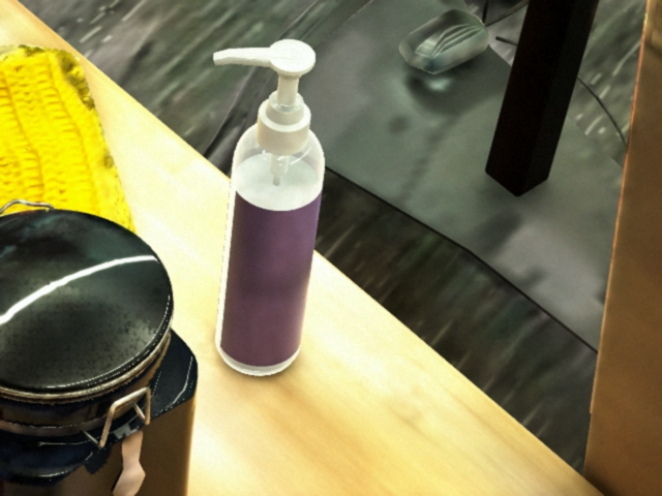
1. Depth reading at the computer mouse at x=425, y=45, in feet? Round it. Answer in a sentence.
The depth at the computer mouse at x=425, y=45 is 8 feet.
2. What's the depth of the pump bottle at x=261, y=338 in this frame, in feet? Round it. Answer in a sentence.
Along the camera's viewing axis, the pump bottle at x=261, y=338 is 4 feet out.
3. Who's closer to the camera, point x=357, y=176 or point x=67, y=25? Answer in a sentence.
Measured from the camera, the closer of point x=357, y=176 and point x=67, y=25 is point x=357, y=176.
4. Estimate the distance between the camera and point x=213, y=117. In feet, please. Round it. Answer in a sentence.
Along the camera's viewing axis, point x=213, y=117 is 9 feet out.
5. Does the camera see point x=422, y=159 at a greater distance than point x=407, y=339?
Yes.
